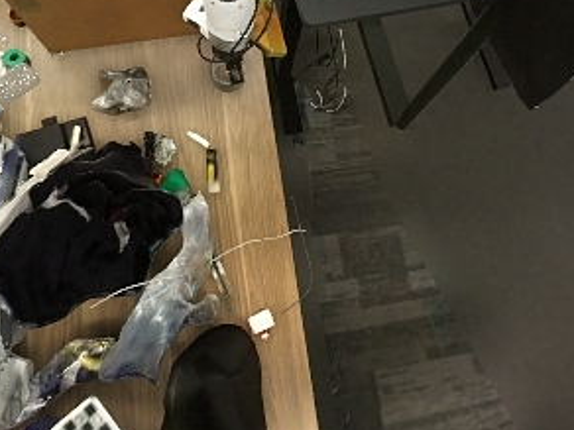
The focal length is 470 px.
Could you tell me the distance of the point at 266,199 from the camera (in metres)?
1.14

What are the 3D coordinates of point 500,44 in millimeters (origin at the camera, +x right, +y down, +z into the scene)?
(288, -231, 588)

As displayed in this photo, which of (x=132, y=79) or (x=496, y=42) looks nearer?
(x=496, y=42)

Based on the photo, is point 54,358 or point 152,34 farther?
point 152,34

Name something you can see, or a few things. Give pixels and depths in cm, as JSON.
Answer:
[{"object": "black cloth", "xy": [93, 256], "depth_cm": 97.0}]

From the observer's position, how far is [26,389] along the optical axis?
40.05 inches

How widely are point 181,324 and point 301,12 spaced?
0.69 meters

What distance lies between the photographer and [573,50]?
0.49m

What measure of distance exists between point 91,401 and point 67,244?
0.942 feet

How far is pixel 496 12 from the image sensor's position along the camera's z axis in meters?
0.56

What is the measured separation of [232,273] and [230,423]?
0.29m

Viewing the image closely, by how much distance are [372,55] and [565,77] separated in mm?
530

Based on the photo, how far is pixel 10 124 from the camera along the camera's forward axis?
44.07 inches

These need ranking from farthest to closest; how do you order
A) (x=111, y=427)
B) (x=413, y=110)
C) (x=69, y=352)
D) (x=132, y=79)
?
(x=132, y=79) → (x=69, y=352) → (x=111, y=427) → (x=413, y=110)

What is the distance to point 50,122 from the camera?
1.12 m

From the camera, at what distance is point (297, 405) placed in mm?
1087

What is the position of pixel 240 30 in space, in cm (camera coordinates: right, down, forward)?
(-7.9, -33.1, 80.8)

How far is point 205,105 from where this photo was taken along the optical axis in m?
1.16
